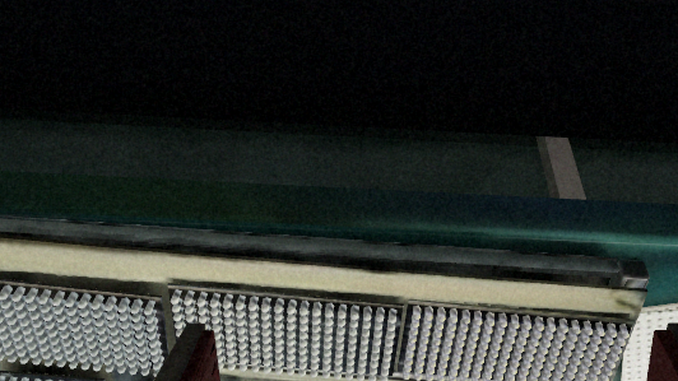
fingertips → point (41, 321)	347mm
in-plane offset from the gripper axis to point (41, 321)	left 219mm, down 151mm
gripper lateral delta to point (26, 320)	left 227mm
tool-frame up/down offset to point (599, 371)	down 196mm
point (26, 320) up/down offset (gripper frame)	down 149mm
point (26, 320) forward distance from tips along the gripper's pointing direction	222mm
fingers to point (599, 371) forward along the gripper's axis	235mm
